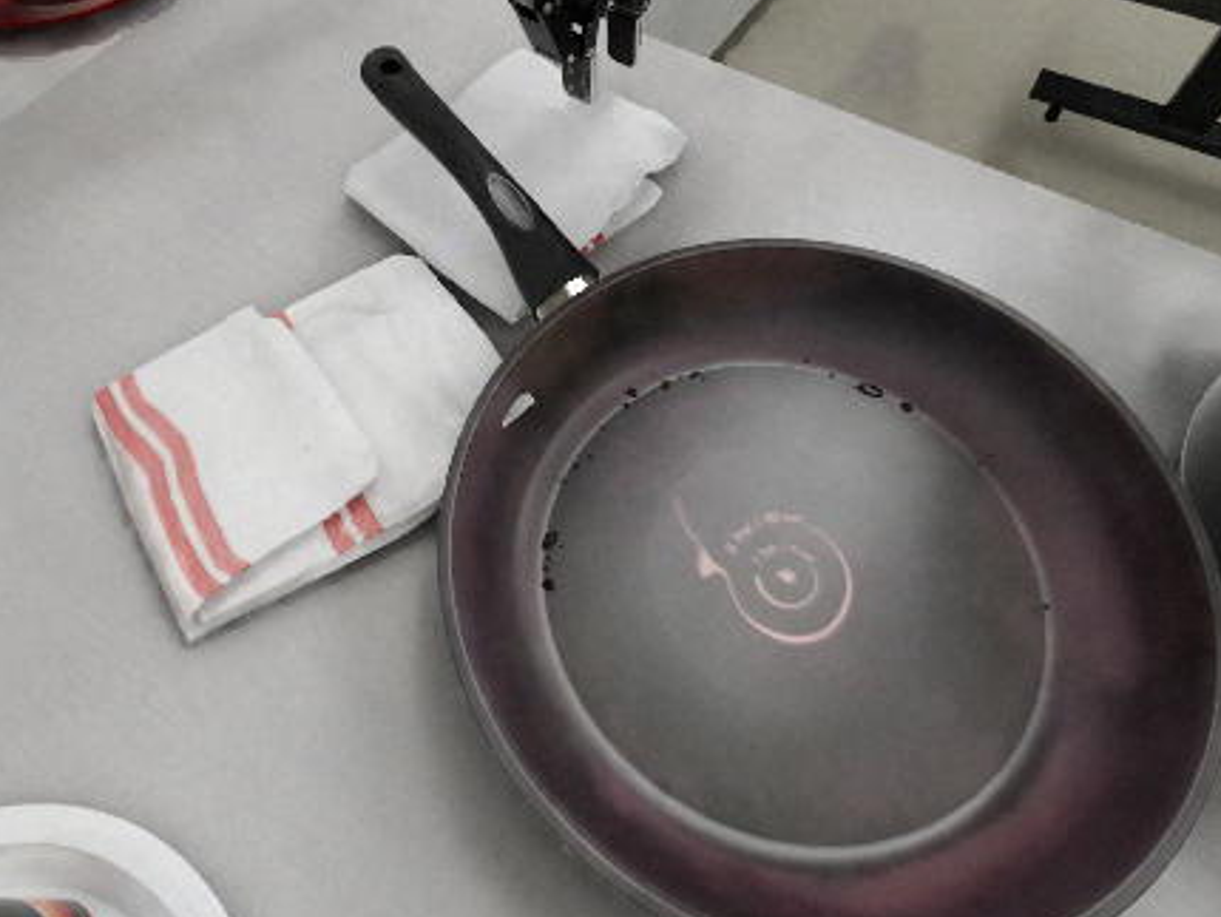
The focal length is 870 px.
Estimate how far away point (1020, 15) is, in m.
1.991
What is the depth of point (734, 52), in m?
1.984
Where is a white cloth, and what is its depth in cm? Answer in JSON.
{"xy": [239, 520], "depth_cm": 41.3}
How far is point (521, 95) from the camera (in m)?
0.579
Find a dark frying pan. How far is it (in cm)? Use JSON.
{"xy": [986, 606], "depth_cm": 39.2}
